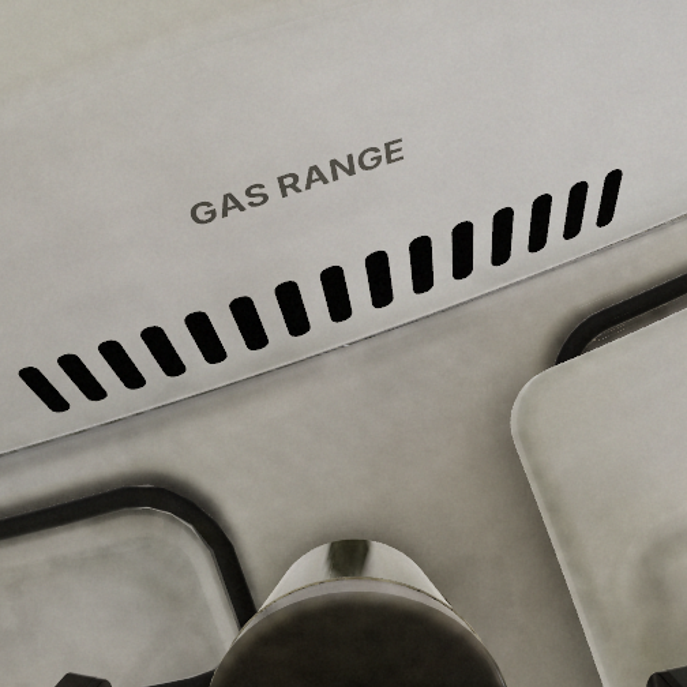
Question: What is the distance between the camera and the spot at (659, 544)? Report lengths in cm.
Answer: 13.7

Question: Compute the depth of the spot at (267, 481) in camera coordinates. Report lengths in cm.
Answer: 18.1

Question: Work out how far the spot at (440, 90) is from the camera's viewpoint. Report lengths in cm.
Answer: 11.5

